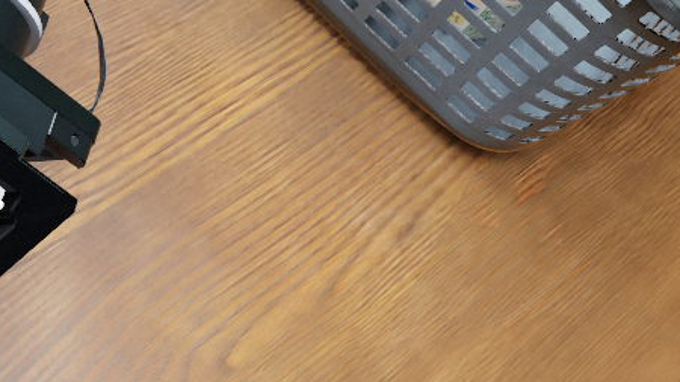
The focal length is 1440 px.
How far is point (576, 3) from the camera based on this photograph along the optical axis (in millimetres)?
774

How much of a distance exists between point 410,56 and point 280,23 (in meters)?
0.096

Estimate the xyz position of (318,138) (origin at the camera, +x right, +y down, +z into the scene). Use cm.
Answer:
(-1.4, -3.4, 92.3)

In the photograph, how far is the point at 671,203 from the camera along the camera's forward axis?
1.019 metres

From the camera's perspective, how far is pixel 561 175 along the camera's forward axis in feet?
3.246

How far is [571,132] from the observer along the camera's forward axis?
1.007 metres

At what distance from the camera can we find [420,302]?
90.8cm

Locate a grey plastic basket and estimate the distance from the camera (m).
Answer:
(452, 82), 0.894 m

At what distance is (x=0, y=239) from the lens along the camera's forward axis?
377 mm

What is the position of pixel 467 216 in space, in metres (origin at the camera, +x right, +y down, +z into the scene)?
(0.084, 0.017, 0.946)

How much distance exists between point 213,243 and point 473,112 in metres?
0.199

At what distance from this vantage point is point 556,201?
0.980 meters

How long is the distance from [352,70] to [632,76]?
0.212m

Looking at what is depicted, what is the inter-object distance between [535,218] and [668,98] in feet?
0.532

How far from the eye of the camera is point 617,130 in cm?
102.4
